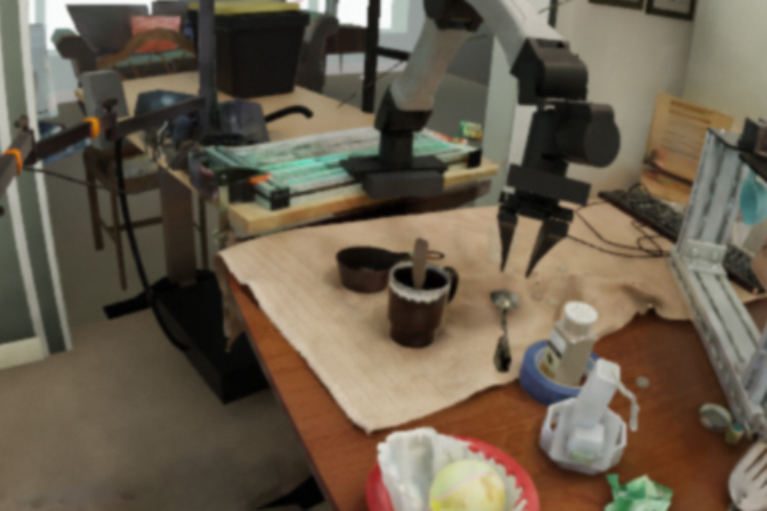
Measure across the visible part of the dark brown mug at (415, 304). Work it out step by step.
Actual size ≈ 7.1 cm
Opposite edges: (387, 302), (445, 308)
Size in pixels = √((445 − 387)² + (308 − 302)²) = 58 px
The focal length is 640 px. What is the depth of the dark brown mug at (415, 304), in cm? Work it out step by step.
Depth = focal length × actual size / size in pixels = 640 × 7.1 / 58 = 78.3 cm
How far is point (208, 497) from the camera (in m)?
1.48
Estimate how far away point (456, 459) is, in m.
0.54
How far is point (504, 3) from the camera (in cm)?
74.8
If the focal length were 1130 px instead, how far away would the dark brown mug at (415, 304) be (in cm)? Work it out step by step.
Depth = focal length × actual size / size in pixels = 1130 × 7.1 / 58 = 138.3 cm
